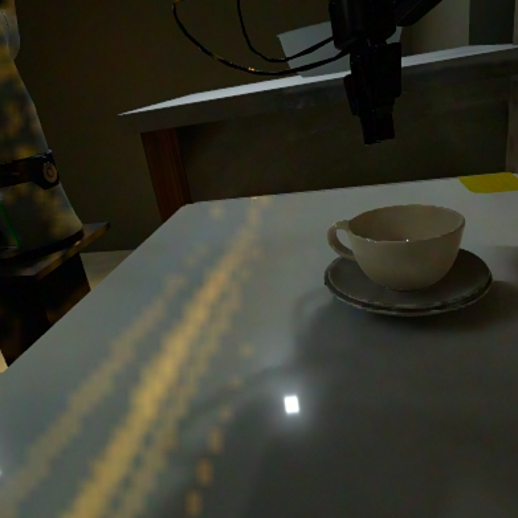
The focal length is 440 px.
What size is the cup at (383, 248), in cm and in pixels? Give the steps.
Real size ~ 12.5 cm
Edges: (331, 248), (459, 248)
Apparent size = 459 - 331 = 128 px
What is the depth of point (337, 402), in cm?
32.1
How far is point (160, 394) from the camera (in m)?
0.363
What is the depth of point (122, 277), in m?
0.607
